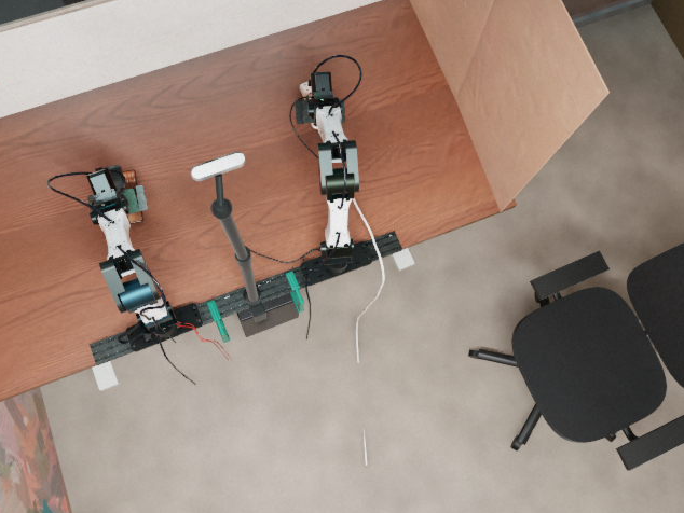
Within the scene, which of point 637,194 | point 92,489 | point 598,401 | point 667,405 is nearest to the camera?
point 598,401

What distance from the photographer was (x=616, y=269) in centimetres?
289.2

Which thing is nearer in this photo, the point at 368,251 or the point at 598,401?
the point at 368,251

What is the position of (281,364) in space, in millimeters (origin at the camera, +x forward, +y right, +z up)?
(2681, -235, -418)

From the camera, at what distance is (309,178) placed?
208.0cm

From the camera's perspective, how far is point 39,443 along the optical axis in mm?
2385

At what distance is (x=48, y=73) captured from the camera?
1951mm

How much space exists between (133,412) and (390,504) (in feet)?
3.330

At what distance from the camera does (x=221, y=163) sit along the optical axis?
109.4 cm

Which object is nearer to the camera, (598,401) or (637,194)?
(598,401)

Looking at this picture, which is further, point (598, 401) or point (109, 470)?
point (109, 470)

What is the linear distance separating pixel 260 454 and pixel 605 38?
2377 millimetres

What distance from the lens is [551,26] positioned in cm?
147.0

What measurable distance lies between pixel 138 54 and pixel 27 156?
441 millimetres

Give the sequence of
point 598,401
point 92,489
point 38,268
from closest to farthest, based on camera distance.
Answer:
point 38,268, point 598,401, point 92,489

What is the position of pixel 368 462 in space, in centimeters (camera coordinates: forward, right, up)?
(261.1, 9.9, -77.5)

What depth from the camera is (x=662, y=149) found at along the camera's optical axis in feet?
10.033

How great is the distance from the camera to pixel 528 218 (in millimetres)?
2922

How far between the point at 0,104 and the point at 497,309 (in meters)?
1.916

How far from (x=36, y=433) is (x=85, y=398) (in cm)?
24.1

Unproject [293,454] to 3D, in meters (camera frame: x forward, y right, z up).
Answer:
(2.598, -0.179, -0.739)

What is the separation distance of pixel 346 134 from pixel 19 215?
97.8cm

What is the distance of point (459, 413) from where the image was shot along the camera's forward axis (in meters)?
2.686
